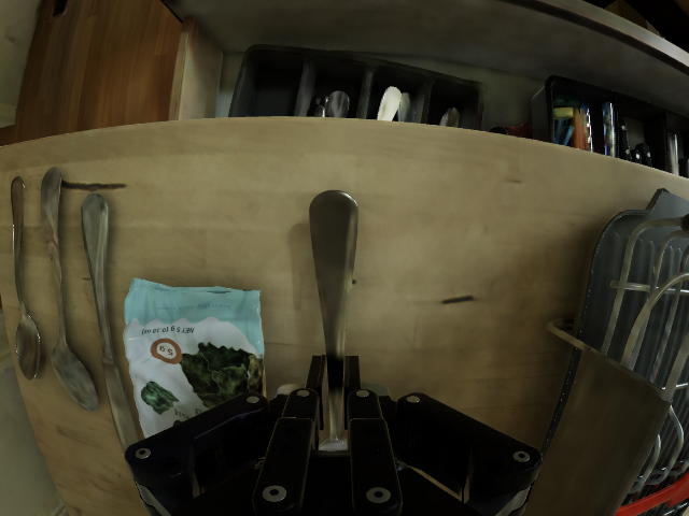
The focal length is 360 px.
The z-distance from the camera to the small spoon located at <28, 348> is twenty-one centimetres.
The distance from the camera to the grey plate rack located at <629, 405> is eleven centimetres.
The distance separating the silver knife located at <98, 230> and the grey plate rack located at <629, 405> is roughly thirty-one centimetres.
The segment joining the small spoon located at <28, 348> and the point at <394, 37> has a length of forty-six centimetres.
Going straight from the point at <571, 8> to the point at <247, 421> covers thirty-seven centimetres.
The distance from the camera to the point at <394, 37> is thirty-three centimetres.
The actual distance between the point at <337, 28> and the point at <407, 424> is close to thirty-six centimetres.
